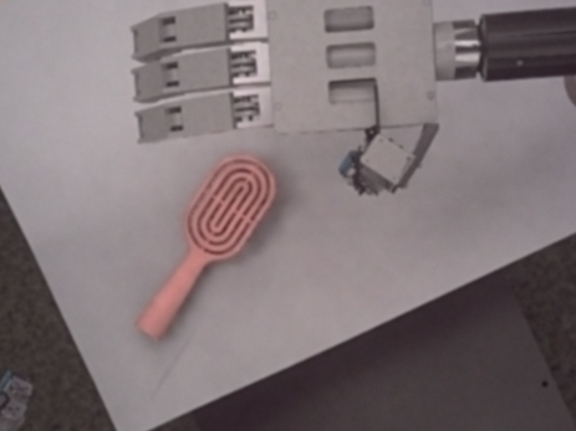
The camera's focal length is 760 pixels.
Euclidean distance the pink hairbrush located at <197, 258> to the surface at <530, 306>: 0.921m.
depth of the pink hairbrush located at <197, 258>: 0.807m.
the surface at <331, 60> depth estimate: 0.526m.
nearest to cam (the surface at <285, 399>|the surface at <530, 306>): The surface at <285, 399>.
